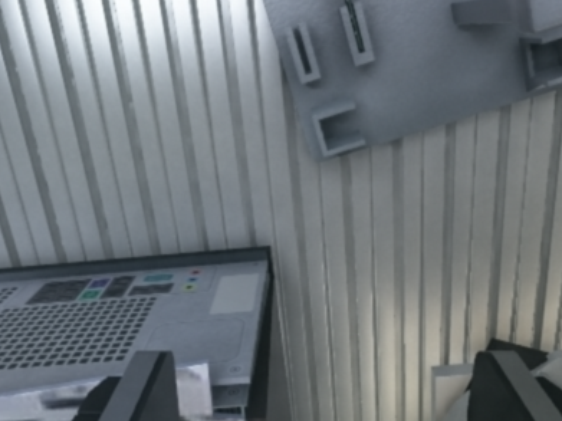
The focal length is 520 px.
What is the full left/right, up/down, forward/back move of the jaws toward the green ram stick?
Right 29 millimetres / up 87 millimetres / forward 272 millimetres
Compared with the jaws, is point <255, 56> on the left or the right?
Left
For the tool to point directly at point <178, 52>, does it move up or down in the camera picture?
Up
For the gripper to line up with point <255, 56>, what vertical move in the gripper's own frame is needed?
Up 57 millimetres
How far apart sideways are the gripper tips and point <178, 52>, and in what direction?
Left 93 millimetres
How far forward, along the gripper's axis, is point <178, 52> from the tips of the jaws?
318 millimetres
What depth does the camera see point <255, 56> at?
377 millimetres
